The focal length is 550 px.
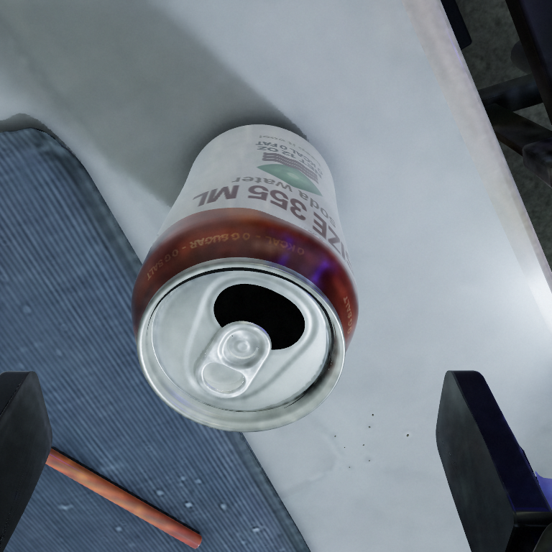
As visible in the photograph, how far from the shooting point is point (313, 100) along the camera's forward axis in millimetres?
232

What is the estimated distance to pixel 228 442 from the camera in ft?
1.052

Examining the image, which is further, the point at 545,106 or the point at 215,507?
the point at 215,507

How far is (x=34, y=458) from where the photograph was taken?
0.113 metres

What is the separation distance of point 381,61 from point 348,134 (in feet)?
0.105

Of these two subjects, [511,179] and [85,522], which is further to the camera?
[85,522]

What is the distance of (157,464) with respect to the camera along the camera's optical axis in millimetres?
331

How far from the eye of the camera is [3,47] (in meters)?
0.223

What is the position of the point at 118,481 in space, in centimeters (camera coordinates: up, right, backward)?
(-12.6, -9.7, -33.8)

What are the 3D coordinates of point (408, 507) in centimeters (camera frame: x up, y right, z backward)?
(-14.7, 8.4, -35.0)

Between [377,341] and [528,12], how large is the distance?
0.166 meters

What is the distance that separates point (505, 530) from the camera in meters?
0.085

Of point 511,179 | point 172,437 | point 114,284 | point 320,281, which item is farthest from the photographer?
point 172,437

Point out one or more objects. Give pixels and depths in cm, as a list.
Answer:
- thin orange-brown rod [55,460]: 32.0 cm

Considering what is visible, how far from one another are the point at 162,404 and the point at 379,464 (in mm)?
135

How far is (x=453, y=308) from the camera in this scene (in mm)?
280

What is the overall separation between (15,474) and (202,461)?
23.6 cm

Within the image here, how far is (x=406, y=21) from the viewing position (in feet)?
0.712
